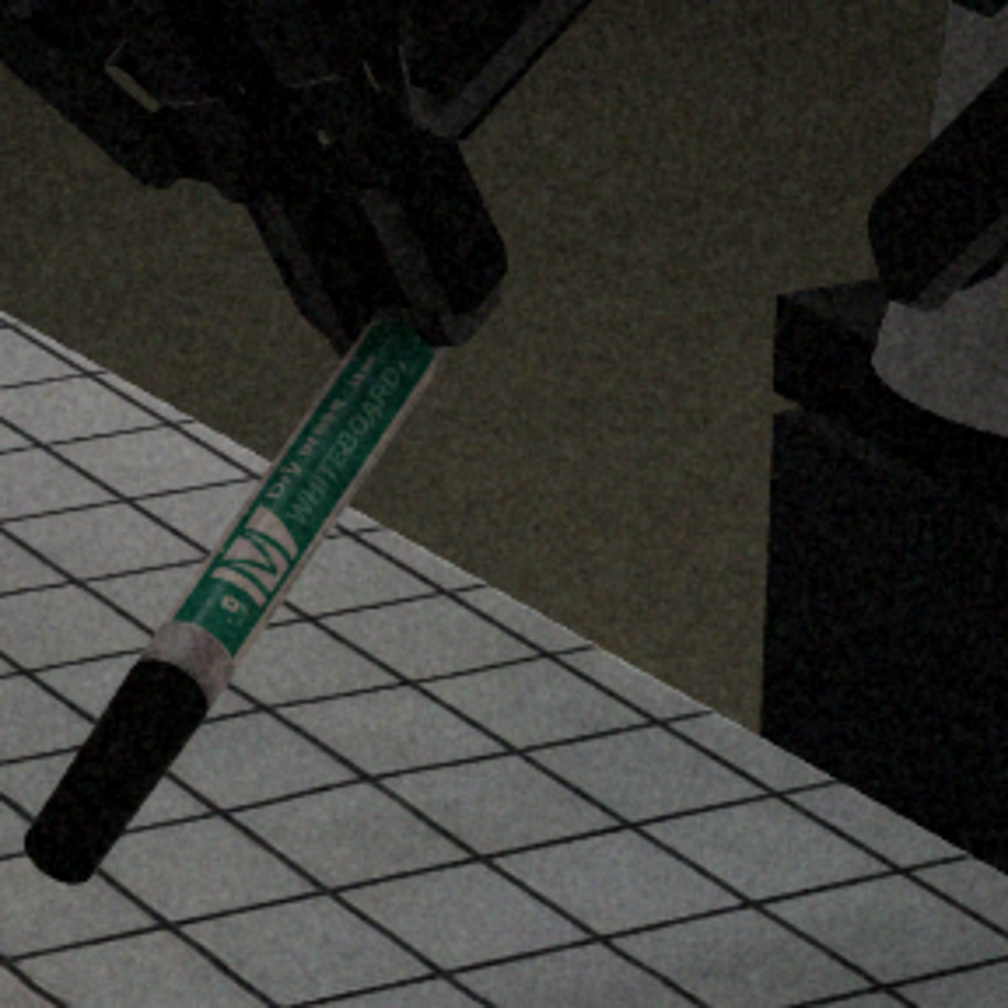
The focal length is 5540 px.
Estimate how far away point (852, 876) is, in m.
1.203
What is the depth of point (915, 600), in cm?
145.7
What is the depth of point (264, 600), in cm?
100.0
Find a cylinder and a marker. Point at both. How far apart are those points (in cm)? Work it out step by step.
Cylinder: at (148, 701), depth ≈ 97.8 cm
Marker: at (264, 523), depth ≈ 100.8 cm
Gap in the image plane ≈ 3.7 cm
Depth gap = 100.8 − 97.8 = 3.0 cm
Total distance = √(gap in the image plane² + depth gap²) = √(3.7² + 3.0²) = 4.8 cm
